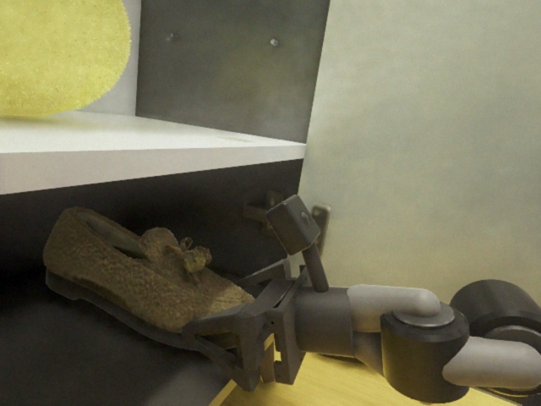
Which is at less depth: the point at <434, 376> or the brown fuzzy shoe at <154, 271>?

the point at <434, 376>

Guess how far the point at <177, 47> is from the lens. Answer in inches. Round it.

19 in

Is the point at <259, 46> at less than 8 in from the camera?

no

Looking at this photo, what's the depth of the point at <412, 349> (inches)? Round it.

9 in

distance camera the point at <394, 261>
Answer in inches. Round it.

15 in

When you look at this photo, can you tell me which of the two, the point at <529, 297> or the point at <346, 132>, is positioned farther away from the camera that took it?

the point at <346, 132>

